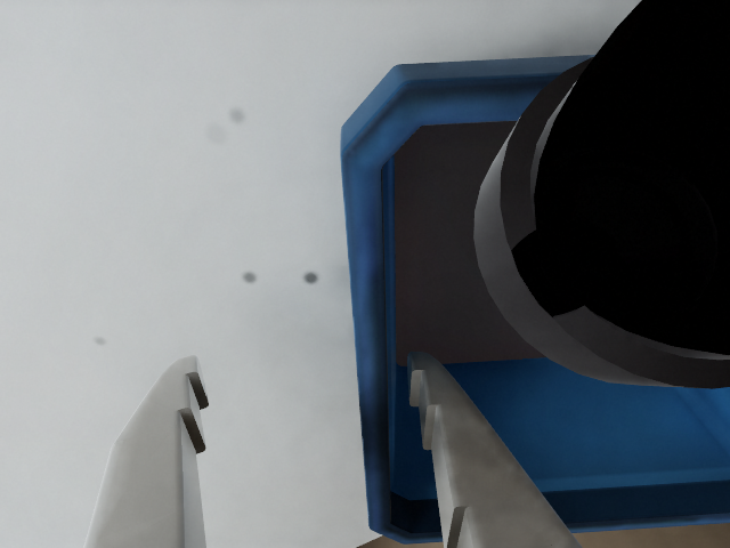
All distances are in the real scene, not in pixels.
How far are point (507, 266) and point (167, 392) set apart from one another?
86 millimetres

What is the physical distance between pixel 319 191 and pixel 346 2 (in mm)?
44

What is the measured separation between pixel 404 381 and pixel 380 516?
0.047 m

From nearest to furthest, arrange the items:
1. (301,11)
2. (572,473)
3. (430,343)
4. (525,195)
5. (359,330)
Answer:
(525,195) < (359,330) < (301,11) < (572,473) < (430,343)

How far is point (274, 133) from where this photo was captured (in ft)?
0.368

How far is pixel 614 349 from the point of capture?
1.6cm

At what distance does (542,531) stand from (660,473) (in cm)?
8.3

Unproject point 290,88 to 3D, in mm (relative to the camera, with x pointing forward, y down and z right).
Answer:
(106, -44, -18)

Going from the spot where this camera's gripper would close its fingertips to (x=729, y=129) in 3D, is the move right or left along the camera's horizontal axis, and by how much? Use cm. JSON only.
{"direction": "right", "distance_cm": 2.3}

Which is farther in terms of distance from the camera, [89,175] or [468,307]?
[468,307]

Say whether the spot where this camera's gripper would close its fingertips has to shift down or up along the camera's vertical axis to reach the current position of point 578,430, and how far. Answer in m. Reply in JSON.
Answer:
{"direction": "down", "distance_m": 0.027}

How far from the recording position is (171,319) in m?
0.143

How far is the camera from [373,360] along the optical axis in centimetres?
8.0

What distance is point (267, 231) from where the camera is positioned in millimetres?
127

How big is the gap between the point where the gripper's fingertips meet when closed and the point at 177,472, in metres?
0.042

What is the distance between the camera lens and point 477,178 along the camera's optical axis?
118 millimetres

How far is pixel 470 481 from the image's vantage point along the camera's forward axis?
0.071 metres

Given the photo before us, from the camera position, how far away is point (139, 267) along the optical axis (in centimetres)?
13.2

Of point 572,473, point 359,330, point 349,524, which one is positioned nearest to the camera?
point 359,330

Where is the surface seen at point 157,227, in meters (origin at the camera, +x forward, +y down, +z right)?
(0.125, -0.013, -0.057)

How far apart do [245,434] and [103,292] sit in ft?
0.250

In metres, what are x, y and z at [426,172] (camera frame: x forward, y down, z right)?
(0.116, -0.026, 0.016)

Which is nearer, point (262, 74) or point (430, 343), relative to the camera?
point (262, 74)

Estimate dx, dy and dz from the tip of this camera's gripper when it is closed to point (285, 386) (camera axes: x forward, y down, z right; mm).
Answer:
(57, 21, -22)

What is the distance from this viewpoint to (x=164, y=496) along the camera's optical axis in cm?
6.9

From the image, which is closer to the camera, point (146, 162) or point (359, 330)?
point (359, 330)

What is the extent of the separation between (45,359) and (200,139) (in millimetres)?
97
